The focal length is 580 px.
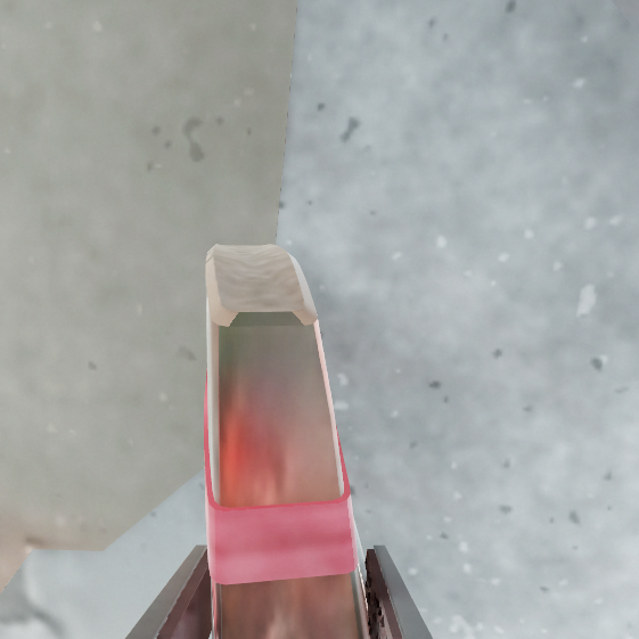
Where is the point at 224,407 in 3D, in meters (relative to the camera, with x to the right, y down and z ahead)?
(-0.018, 0.017, 0.110)

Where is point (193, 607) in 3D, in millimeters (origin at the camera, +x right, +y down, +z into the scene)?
(-29, 66, 132)

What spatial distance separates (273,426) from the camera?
0.369 feet

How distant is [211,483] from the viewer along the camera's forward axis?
0.405 ft

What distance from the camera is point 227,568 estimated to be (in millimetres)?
117

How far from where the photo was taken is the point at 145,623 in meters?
0.117

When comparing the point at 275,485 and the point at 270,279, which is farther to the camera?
the point at 270,279

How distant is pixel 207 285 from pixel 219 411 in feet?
0.100

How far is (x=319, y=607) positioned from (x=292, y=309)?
0.214 ft

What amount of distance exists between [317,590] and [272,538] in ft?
0.056

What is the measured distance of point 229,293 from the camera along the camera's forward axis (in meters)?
0.120

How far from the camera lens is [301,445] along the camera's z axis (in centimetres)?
11.4

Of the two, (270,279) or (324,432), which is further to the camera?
(270,279)

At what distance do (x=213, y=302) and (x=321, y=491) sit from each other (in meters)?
0.044

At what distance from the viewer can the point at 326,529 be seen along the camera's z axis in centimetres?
11.9

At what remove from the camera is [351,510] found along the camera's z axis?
0.121m
